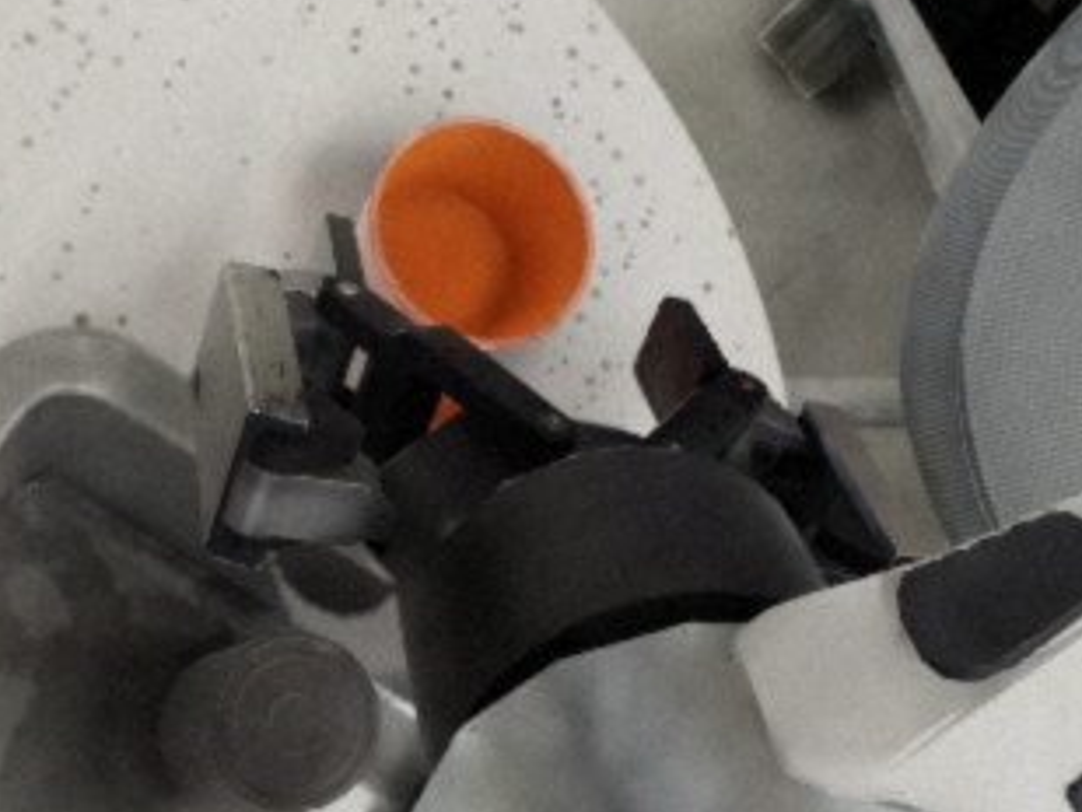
Operator: Depth to the grey cup at 222,736, please.
1. 34in
2. 17in
3. 4in
4. 8in
Robot: 2.
Operator: Across, is the grey cup at 222,736 bigger than 3.7in?
1. No
2. Yes
Robot: 1.
